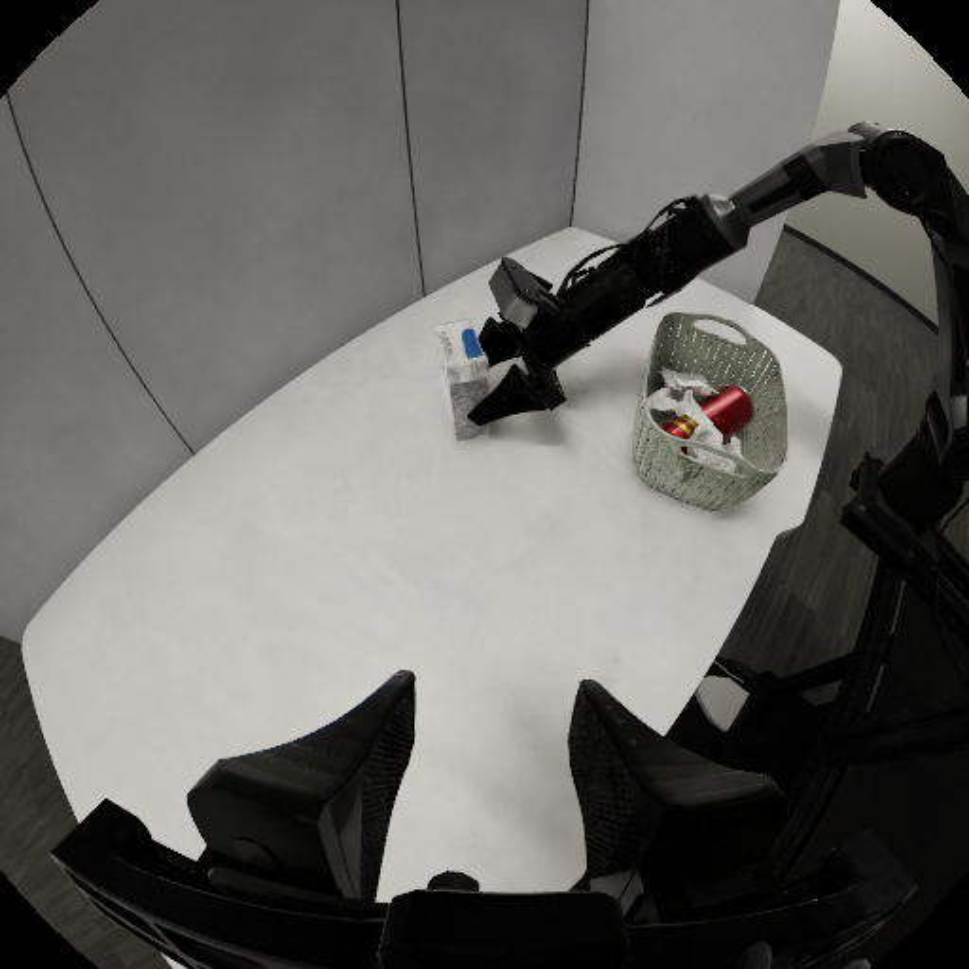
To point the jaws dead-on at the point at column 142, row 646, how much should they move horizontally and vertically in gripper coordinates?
left 36.1 cm and down 12.4 cm
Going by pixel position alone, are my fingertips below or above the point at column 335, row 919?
above
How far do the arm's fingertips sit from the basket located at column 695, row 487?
32.1 cm
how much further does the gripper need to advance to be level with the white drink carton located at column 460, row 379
27.3 cm
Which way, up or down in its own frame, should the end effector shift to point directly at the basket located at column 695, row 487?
up
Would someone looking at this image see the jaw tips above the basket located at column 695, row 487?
no
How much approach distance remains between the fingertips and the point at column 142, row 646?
18.2 cm
